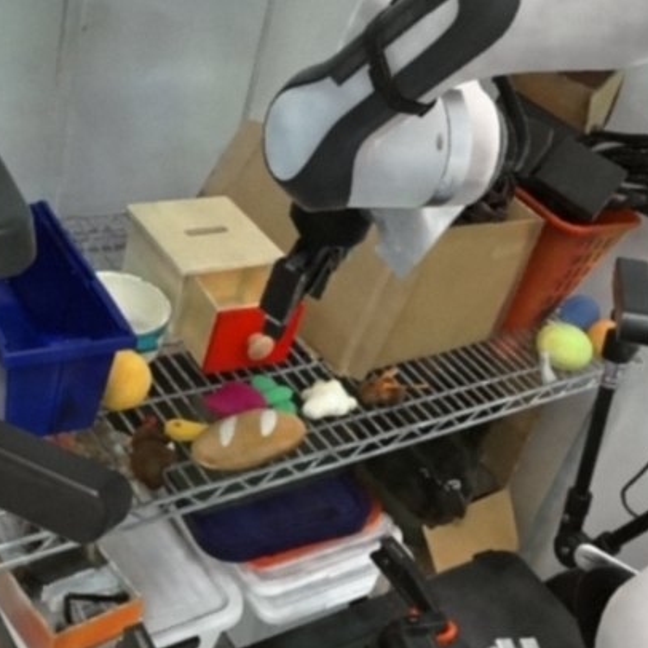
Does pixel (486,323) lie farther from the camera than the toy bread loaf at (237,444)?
yes
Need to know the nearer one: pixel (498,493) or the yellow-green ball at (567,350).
The nearer to the camera, of pixel (498,493) and the yellow-green ball at (567,350), is the yellow-green ball at (567,350).
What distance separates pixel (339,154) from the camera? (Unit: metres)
The camera sees pixel (339,154) at a depth of 0.67 m.
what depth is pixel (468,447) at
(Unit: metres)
The camera's distance to pixel (468,447) comes out to 1.79 m.
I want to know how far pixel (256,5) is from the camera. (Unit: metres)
The distance from the camera to pixel (256,5) is 2.11 m.
